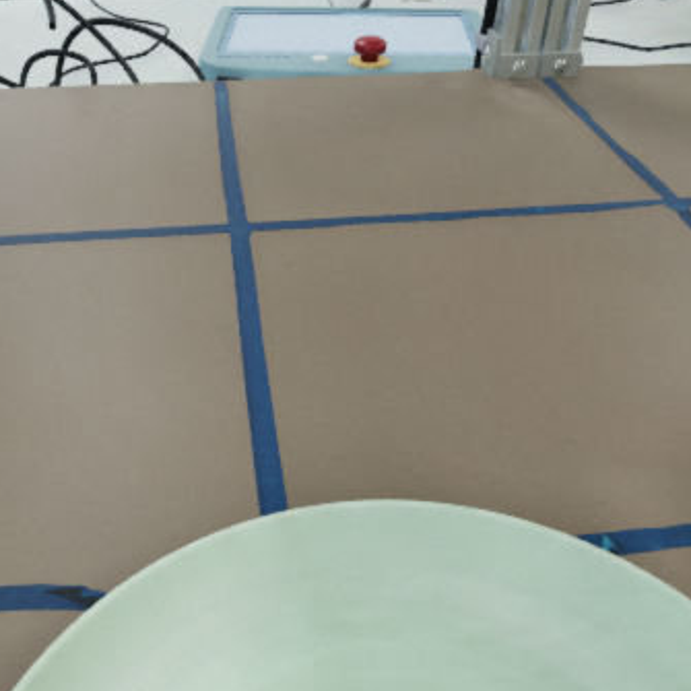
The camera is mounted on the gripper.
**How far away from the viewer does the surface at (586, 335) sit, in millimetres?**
The camera is 344 millimetres from the surface at (586, 335).

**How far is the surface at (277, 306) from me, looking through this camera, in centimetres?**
35.7 centimetres from the camera.

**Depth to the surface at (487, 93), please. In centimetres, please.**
Roughly 60.5 centimetres.

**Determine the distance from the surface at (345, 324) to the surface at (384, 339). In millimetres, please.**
It comes to 20 millimetres.

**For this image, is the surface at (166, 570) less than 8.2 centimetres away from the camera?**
nope

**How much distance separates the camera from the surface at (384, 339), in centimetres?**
33.7 centimetres.

